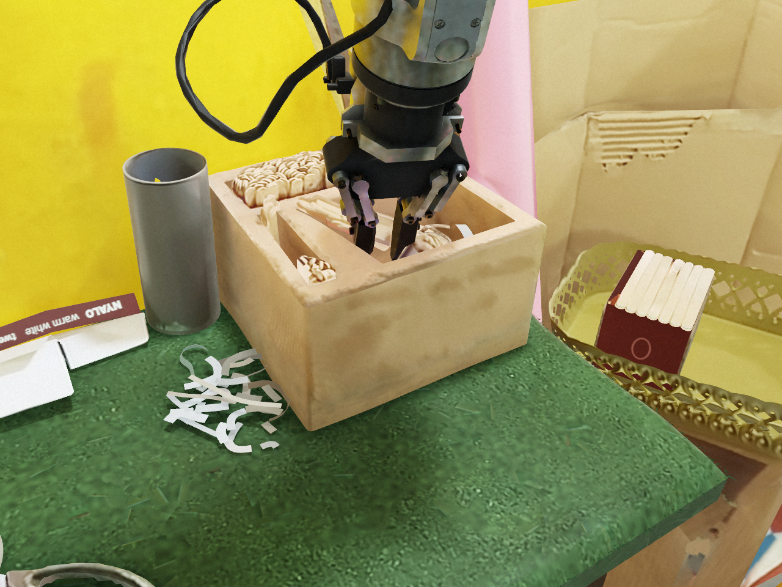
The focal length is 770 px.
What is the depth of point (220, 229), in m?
0.593
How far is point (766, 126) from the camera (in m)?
0.791
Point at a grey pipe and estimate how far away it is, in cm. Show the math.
Pixel: (153, 206)
Edges: (162, 147), (190, 333)
Span in pixels = sqrt((190 - 162)**2 + (333 - 147)**2) = 188 px
True span ~ 14.4 cm
Distance from the camera = focal length * true span / span in pixels = 770 * 14.4 / 188 = 59.0 cm
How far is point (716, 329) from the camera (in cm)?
77.1
